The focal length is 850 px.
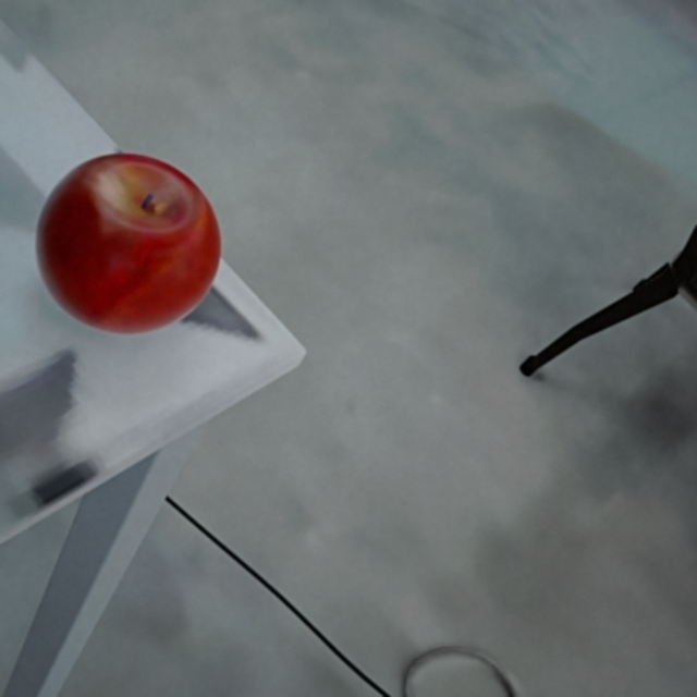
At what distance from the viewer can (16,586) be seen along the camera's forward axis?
1076 millimetres

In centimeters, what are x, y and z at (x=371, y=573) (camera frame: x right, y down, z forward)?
(3.6, 34.6, 130.6)

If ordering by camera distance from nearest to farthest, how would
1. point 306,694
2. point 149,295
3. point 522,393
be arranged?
point 149,295
point 306,694
point 522,393

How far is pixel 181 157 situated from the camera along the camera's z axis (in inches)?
67.17

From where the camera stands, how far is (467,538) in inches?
56.09

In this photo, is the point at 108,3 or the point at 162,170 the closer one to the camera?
the point at 162,170

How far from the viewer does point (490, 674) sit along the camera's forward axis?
1.285 m

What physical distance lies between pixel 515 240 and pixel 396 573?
0.990 metres

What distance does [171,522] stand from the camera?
3.995 ft

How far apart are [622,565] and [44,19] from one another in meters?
1.596

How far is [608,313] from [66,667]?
119.4 cm

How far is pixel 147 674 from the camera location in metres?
1.077

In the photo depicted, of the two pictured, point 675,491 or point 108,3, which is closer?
point 675,491

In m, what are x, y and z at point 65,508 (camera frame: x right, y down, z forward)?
(-0.388, 0.219, 1.165)

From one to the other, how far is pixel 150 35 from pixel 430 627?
55.67 inches

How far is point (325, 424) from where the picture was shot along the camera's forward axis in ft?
4.741

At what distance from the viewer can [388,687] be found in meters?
1.203
